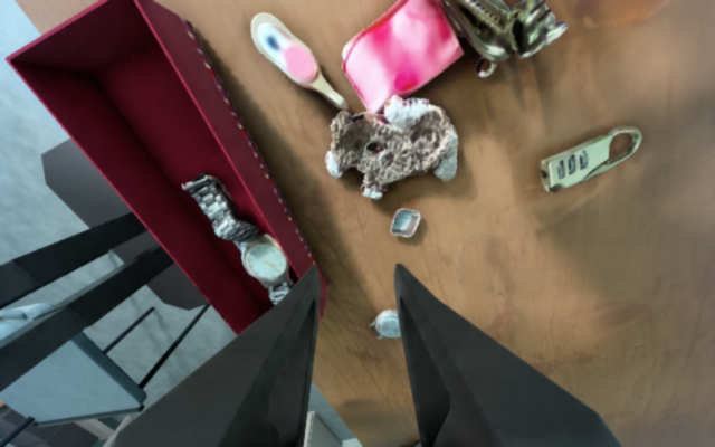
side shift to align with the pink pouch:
0.029 m right
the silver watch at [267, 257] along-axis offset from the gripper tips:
0.041 m
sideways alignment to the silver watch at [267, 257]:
0.062 m left
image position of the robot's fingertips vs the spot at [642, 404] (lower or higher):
higher
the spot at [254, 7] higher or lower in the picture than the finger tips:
higher
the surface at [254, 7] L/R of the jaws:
left
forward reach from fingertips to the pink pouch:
0.057 m
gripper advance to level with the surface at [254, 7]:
0.072 m
